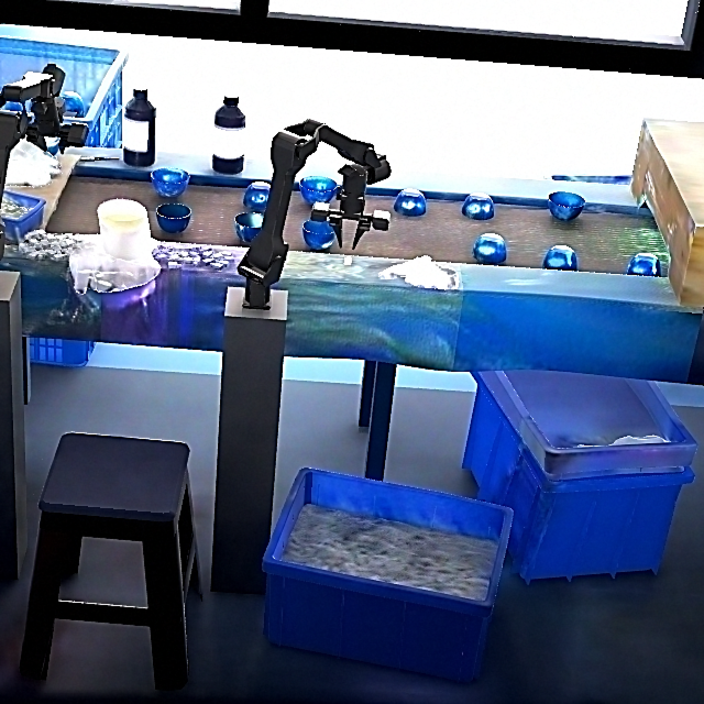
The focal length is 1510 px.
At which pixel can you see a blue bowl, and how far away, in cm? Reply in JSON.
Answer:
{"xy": [176, 184], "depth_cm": 392.5}

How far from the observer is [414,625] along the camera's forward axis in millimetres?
3533

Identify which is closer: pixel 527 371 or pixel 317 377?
pixel 527 371

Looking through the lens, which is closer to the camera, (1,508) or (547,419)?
(1,508)

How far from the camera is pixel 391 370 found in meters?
3.92

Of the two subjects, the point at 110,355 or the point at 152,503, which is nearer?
the point at 152,503

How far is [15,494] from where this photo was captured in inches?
143.96

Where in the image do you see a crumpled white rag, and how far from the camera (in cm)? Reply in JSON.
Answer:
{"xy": [437, 277], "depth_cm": 362.1}

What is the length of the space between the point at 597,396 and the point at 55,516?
1.57 metres

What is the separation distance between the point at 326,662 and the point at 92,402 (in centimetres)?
128.6

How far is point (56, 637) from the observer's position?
11.863 feet

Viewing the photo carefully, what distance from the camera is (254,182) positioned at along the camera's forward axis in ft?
13.35

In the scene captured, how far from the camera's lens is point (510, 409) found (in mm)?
3934

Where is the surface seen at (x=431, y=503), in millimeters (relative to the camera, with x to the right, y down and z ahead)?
(201, 380, 3807)

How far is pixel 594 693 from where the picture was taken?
3.61 meters

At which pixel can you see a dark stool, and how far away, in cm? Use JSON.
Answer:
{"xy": [133, 480], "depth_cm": 340.3}

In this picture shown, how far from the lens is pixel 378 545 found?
146.56 inches

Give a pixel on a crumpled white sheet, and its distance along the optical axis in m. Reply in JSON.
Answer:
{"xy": [108, 271], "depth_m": 3.543}

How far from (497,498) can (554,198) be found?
0.83 meters

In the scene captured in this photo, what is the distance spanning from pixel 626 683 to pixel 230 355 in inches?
48.94

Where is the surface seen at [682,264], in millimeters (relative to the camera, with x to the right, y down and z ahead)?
(795, -210, 3641)
